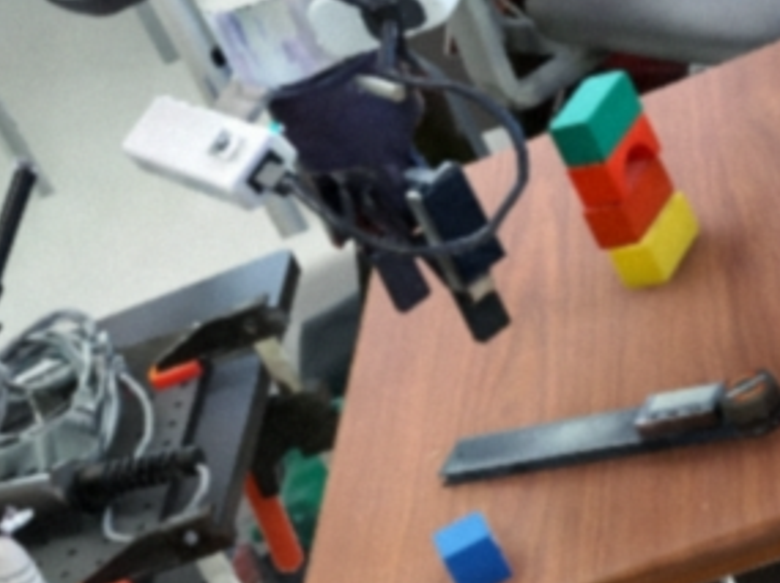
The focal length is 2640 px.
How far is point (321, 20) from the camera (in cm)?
129.9
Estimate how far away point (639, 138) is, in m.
1.60
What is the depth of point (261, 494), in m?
1.87
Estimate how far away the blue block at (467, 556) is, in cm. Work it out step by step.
True size ~ 3.0 cm
Edges: (446, 568), (497, 542)
Size in pixels = sqrt((497 - 446)**2 + (568 - 542)**2) = 57 px
Distance = focal length * true size / size in pixels = 2640 * 3.0 / 57 = 138.9 cm
